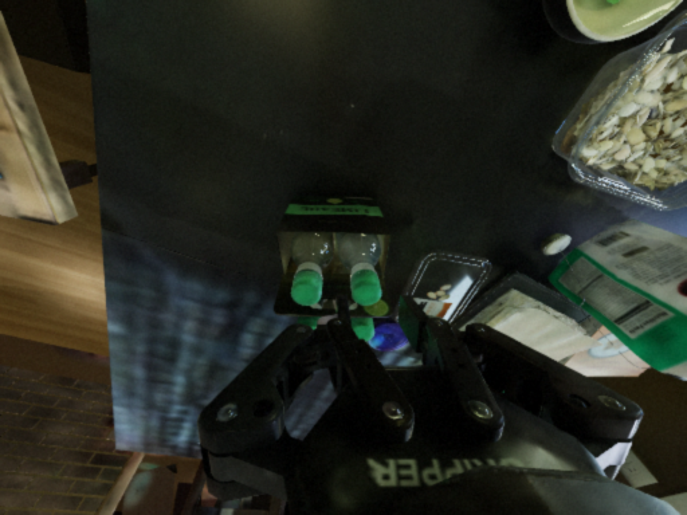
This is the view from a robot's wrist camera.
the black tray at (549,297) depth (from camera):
385 mm
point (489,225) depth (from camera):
351 mm
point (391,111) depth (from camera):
264 mm
